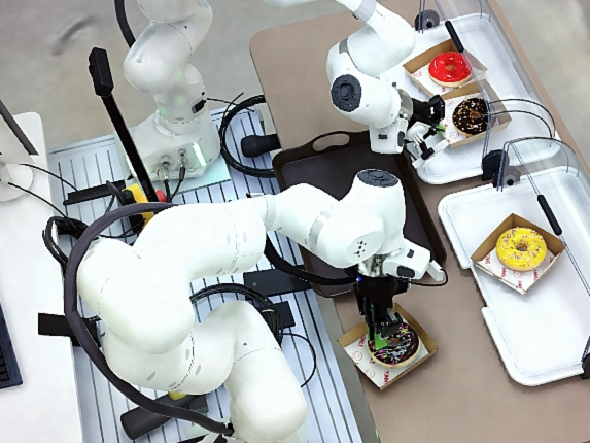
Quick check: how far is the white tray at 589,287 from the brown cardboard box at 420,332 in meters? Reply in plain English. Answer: The 3D distance between the white tray at 589,287 and the brown cardboard box at 420,332 comes to 0.34 metres.
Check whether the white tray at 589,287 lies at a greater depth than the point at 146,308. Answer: yes
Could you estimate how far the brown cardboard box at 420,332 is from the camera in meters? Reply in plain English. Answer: The camera is separated from the brown cardboard box at 420,332 by 2.12 metres.
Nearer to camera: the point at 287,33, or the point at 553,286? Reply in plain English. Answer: For the point at 287,33 versus the point at 553,286, closer to the camera is the point at 553,286.
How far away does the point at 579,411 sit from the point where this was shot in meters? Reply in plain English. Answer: The distance between the lens and the point at 579,411 is 2.01 metres.
